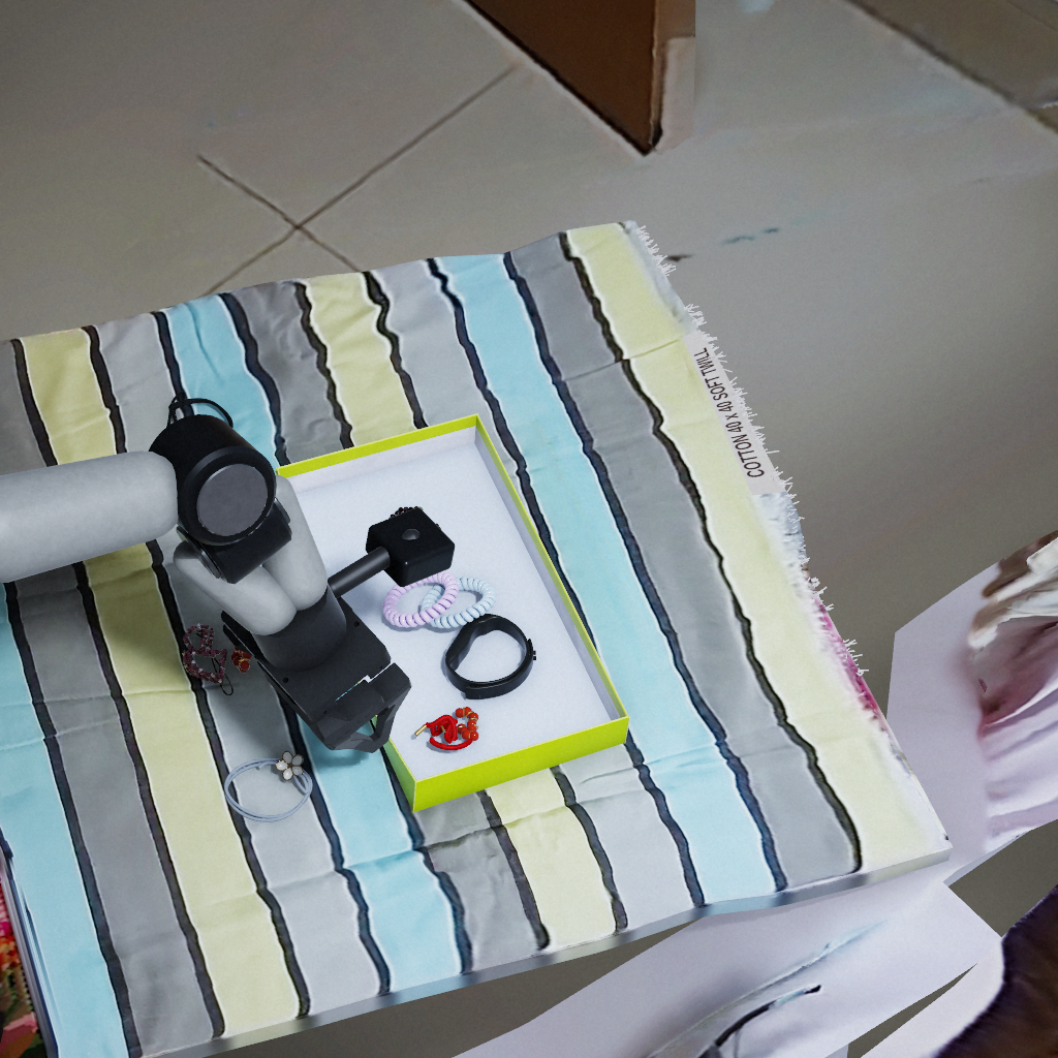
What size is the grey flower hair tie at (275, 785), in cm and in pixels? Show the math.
True span ≈ 5.5 cm
Edge pixels: (228, 802), (308, 775)
Span in pixels = sqrt((308 - 228)^2 + (802 - 775)^2) = 84 px
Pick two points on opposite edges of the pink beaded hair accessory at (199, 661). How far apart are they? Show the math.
True span ≈ 2.8 cm
Edge pixels: (184, 664), (226, 657)
Span in pixels = sqrt((226 - 184)^2 + (664 - 657)^2) = 43 px
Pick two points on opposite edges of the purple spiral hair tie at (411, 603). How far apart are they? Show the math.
True span ≈ 5.4 cm
Edge pixels: (383, 612), (458, 590)
Span in pixels = sqrt((458 - 383)^2 + (612 - 590)^2) = 78 px
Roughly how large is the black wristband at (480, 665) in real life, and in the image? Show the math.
True span ≈ 6.1 cm
Edge pixels: (457, 689), (519, 627)
Span in pixels = sqrt((519 - 457)^2 + (689 - 627)^2) = 88 px
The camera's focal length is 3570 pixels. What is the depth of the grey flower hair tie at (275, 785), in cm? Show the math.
Depth = focal length * true span / span in pixels = 3570 * 5.5 / 84 = 233.8 cm
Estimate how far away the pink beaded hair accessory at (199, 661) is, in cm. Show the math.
Depth = focal length * true span / span in pixels = 3570 * 2.8 / 43 = 232.5 cm
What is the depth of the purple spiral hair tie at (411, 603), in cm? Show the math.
Depth = focal length * true span / span in pixels = 3570 * 5.4 / 78 = 247.2 cm
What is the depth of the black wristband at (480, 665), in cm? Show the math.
Depth = focal length * true span / span in pixels = 3570 * 6.1 / 88 = 247.5 cm
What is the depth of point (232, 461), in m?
2.098
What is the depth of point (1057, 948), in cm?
230.9
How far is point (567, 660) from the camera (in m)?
2.415
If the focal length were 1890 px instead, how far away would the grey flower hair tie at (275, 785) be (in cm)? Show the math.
Depth = focal length * true span / span in pixels = 1890 * 5.5 / 84 = 123.8 cm
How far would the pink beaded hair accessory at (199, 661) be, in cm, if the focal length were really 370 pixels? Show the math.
Depth = focal length * true span / span in pixels = 370 * 2.8 / 43 = 24.1 cm
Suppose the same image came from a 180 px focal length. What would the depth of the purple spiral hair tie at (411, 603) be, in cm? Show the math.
Depth = focal length * true span / span in pixels = 180 * 5.4 / 78 = 12.5 cm
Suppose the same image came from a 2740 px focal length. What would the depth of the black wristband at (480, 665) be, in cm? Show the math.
Depth = focal length * true span / span in pixels = 2740 * 6.1 / 88 = 189.9 cm
